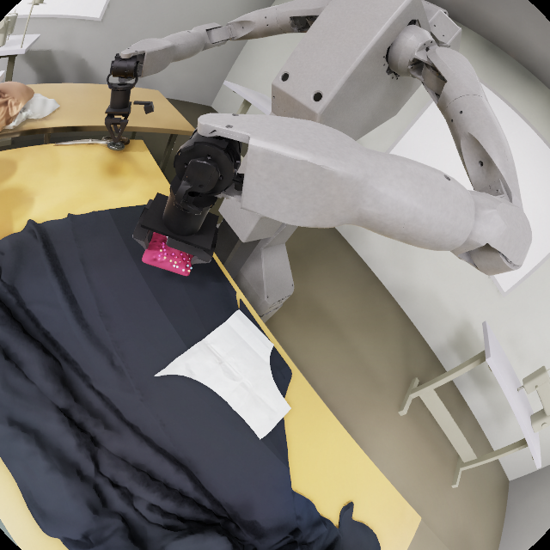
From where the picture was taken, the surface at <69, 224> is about 0.390 m away.
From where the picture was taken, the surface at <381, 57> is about 0.408 m away.
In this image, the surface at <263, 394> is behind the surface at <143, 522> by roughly 0.222 m.
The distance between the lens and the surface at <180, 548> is 0.164 m.
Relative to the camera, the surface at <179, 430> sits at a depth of 0.303 m.
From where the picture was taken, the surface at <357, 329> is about 1.903 m away.
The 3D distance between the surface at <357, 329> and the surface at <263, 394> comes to 1.650 m.
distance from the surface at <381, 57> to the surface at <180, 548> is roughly 0.931 m
